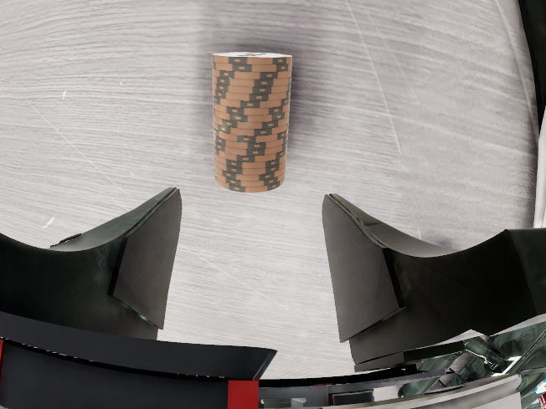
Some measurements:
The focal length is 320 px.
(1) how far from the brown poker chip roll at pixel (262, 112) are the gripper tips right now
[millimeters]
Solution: ~34 mm
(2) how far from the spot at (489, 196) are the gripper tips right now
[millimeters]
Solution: ~168 mm
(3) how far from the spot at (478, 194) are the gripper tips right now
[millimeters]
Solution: ~158 mm
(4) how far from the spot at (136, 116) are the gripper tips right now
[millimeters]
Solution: ~102 mm
